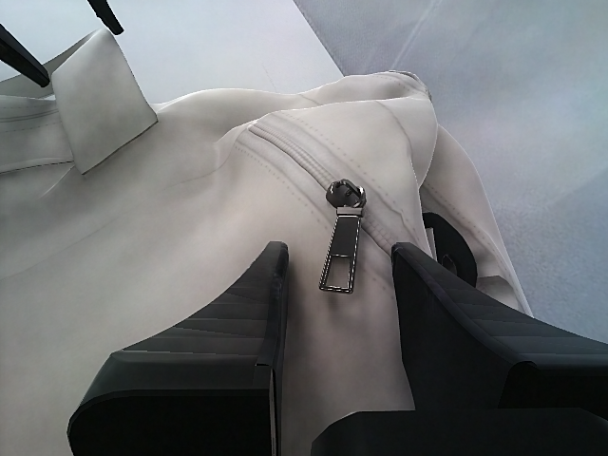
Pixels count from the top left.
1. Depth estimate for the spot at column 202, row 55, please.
Approximately 0.384 meters
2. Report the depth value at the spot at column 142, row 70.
Approximately 0.346 meters
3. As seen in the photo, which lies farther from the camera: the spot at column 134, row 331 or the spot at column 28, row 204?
The spot at column 28, row 204
